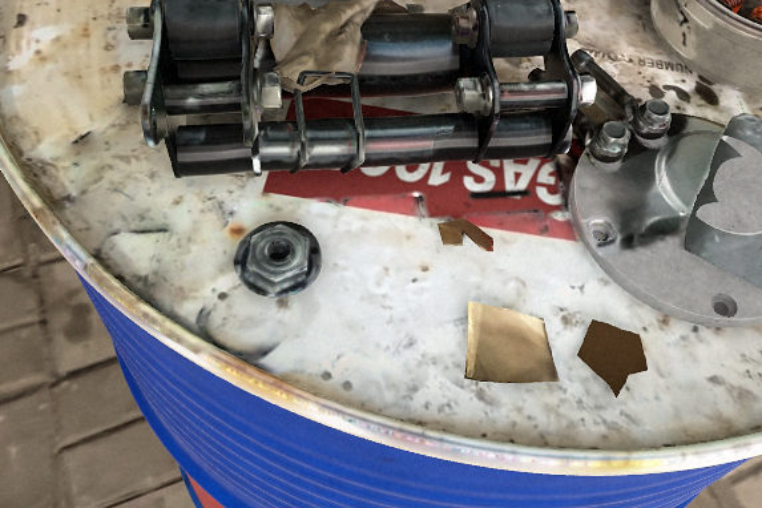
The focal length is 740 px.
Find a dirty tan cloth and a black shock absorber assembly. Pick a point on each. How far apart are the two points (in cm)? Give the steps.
Dirty tan cloth: at (338, 44), depth ≈ 33.2 cm
Black shock absorber assembly: at (208, 47), depth ≈ 30.4 cm
Difference in the image plane ≈ 5.1 cm
Depth difference = 33.2 - 30.4 = 2.8 cm
Distance = √(difference in the image plane² + depth difference²) = √(5.1² + 2.8²) = 5.8 cm
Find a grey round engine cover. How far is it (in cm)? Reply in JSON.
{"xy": [648, 205], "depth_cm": 34.3}
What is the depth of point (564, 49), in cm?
32.2
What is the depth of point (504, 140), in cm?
33.8
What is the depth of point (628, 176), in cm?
35.2
